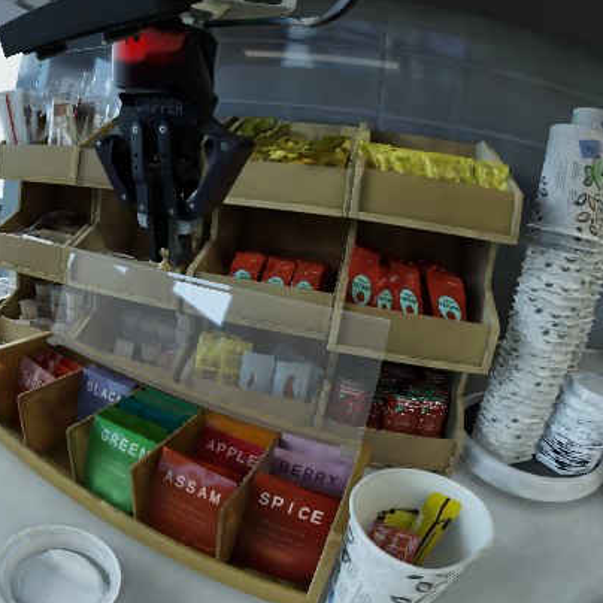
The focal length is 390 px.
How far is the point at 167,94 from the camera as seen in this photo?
0.703 feet

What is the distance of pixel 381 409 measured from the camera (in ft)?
1.49

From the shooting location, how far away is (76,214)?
0.56 m

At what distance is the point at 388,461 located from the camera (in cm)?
40.8

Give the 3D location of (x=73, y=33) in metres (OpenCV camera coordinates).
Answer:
(-0.108, -0.125, 0.133)

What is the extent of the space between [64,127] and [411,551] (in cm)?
58.0

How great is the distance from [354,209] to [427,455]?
274 mm

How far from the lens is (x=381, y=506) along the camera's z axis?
0.24 meters

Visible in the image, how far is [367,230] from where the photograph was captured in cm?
50.8

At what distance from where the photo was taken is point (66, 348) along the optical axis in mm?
380

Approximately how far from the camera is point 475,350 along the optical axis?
1.192 feet

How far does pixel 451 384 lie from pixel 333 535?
0.32m

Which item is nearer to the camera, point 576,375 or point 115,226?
point 576,375

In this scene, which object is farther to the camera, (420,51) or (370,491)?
(420,51)

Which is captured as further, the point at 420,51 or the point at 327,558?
the point at 420,51

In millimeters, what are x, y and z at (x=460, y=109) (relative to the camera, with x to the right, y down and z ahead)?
(240, -271, 496)

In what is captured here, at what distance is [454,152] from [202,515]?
0.50 m
